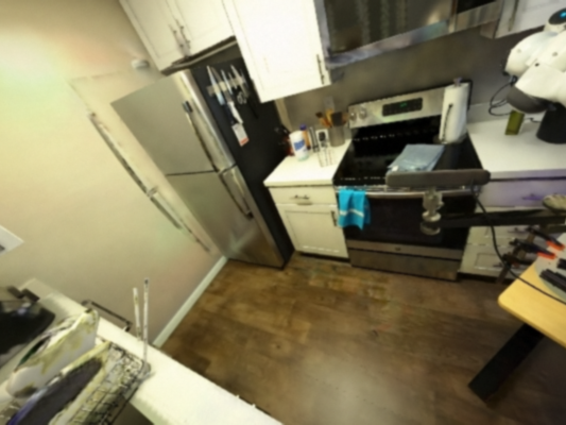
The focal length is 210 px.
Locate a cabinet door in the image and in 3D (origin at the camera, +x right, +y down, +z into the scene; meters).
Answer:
(320, 223), at (0.315, 0.086, 1.637)

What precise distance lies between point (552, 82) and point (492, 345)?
1.361 m

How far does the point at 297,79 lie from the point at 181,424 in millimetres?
1638

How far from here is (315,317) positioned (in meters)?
1.584

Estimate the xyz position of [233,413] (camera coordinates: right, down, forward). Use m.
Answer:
(-0.121, 0.517, 0.553)

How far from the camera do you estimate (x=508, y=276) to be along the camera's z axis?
1.188 metres

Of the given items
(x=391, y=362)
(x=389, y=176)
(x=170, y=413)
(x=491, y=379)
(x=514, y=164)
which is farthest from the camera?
(x=391, y=362)

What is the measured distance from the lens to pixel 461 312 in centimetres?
124.9

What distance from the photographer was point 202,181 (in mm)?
1623

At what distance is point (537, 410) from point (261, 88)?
2.305m

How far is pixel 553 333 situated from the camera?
492 millimetres

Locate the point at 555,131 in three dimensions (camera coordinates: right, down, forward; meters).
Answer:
(1.277, -0.380, 0.848)

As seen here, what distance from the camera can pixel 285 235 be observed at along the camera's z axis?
6.643ft

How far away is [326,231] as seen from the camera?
5.444 ft

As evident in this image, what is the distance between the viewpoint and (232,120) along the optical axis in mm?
1383

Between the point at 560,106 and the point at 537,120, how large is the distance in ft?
1.090

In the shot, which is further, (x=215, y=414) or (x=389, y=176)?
(x=215, y=414)

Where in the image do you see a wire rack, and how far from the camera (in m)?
(144, 361), 0.728 m

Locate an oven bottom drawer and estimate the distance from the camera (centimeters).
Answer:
[380,257], 156.2 centimeters

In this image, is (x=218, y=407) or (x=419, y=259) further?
(x=419, y=259)
